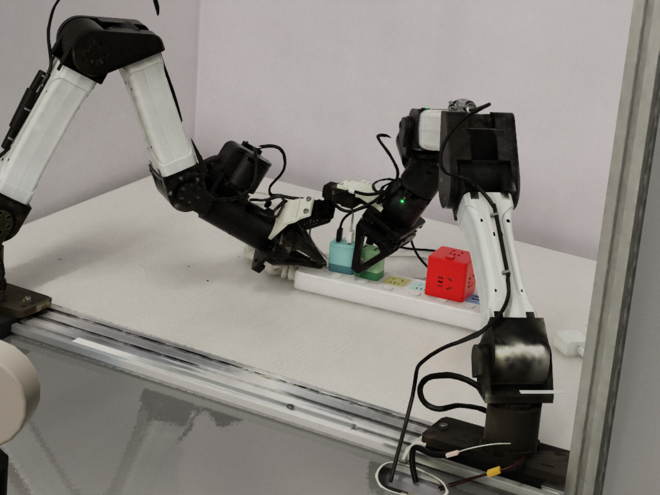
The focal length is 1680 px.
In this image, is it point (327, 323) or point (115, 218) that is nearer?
point (327, 323)

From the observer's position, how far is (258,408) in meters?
2.093

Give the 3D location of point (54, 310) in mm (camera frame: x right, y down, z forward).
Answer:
(-381, 87, 2324)

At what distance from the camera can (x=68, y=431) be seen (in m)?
2.014

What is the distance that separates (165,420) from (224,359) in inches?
6.84

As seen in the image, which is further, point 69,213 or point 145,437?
point 69,213

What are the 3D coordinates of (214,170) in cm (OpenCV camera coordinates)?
(-16.5, -11.0, 241.1)

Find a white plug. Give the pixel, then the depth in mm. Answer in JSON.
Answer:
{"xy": [570, 346], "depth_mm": 2329}

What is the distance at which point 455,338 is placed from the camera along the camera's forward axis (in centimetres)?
236.8

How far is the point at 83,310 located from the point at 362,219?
41.7cm

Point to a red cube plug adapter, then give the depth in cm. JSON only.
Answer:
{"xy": [459, 281], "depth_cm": 240.7}

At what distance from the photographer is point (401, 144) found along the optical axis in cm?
238.3

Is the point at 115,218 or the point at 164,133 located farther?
the point at 115,218

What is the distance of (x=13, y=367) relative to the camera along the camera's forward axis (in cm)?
114.7

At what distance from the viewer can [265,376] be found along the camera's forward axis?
7.134ft

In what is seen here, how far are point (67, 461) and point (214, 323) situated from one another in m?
0.456

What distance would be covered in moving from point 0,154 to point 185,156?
25.5 cm

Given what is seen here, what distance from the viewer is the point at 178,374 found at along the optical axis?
2.153 metres

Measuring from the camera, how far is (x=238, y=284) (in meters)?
2.500
